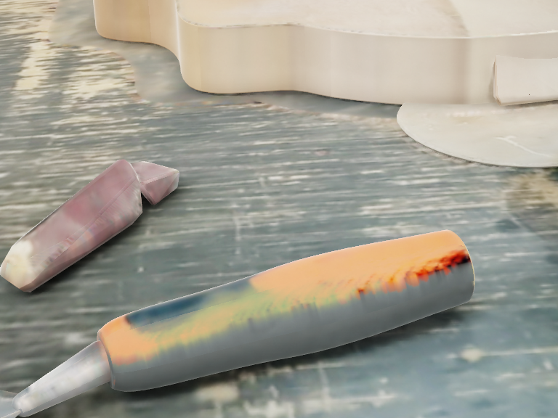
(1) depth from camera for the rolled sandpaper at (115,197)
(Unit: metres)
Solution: 0.517 metres
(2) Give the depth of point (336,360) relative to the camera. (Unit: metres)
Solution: 0.426 metres
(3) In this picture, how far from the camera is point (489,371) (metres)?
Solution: 0.416 metres
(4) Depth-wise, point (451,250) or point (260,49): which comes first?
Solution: point (451,250)
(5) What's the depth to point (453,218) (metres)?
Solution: 0.522 metres
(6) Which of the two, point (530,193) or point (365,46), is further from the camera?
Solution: point (365,46)
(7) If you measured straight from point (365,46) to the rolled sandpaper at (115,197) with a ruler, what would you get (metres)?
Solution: 0.178 metres
